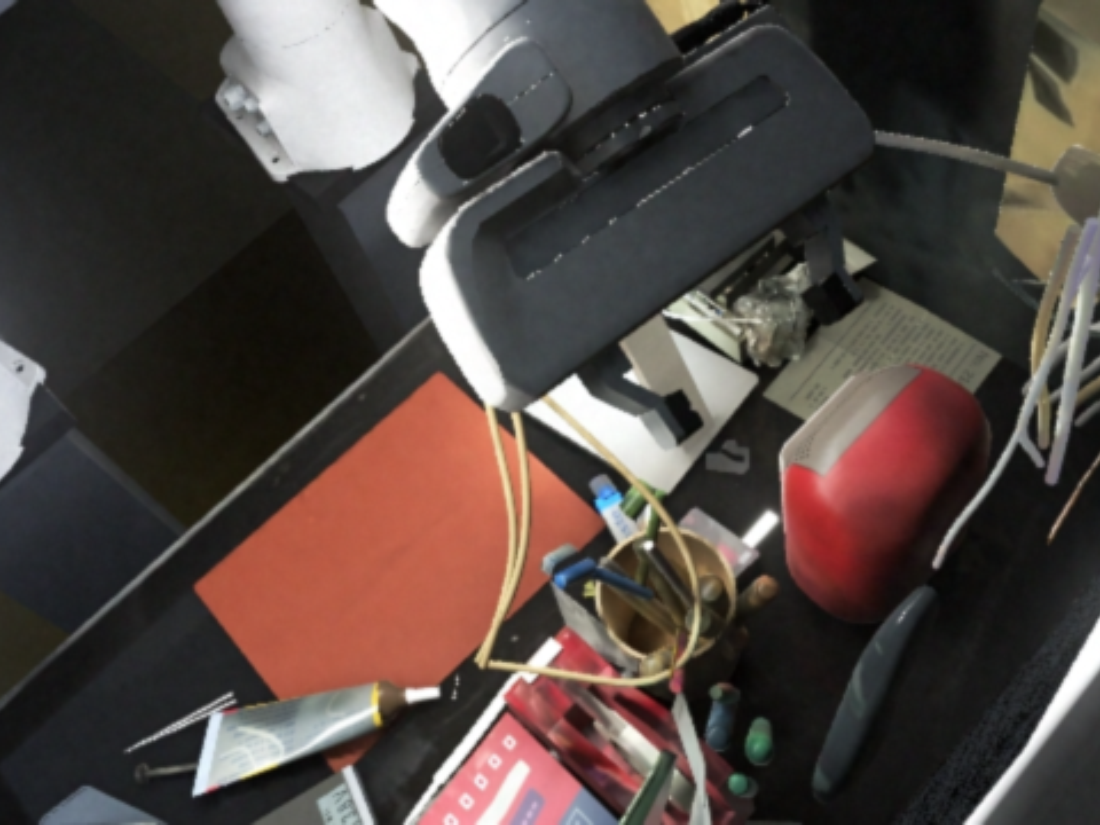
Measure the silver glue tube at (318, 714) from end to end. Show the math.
Actual size: about 15.1 cm
Edge pixels: (202, 755), (396, 687)
Size in the image = sqrt((396 - 202)^2 + (755 - 687)^2) = 206 px
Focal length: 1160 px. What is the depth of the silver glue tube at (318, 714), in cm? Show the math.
Distance from the camera = focal length * actual size / size in the image = 1160 * 15.1 / 206 = 85.0 cm
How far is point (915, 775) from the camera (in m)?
0.745
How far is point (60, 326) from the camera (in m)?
2.132
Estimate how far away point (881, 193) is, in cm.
85.2
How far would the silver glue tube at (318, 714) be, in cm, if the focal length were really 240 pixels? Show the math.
Distance from the camera = focal length * actual size / size in the image = 240 * 15.1 / 206 = 17.6 cm
